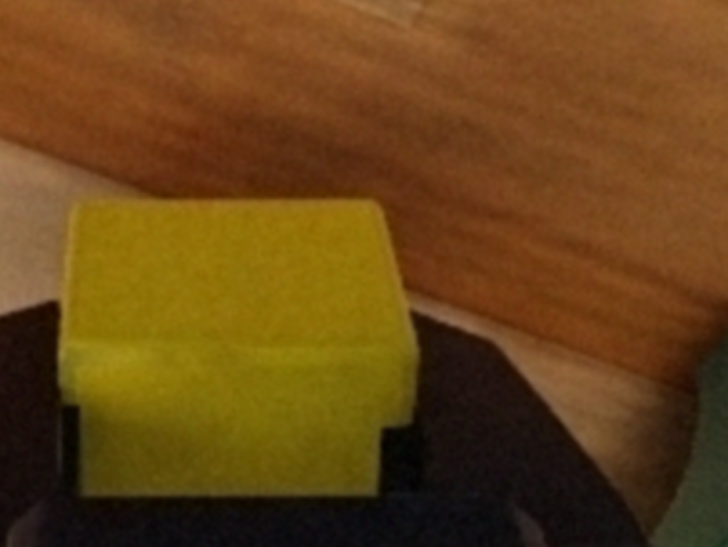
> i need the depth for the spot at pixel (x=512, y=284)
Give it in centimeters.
22.3 centimetres
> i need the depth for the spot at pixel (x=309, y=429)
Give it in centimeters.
15.3 centimetres
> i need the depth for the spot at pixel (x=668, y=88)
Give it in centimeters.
21.3 centimetres
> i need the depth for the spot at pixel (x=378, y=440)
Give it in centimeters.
15.4 centimetres
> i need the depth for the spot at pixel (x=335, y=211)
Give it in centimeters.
17.2 centimetres
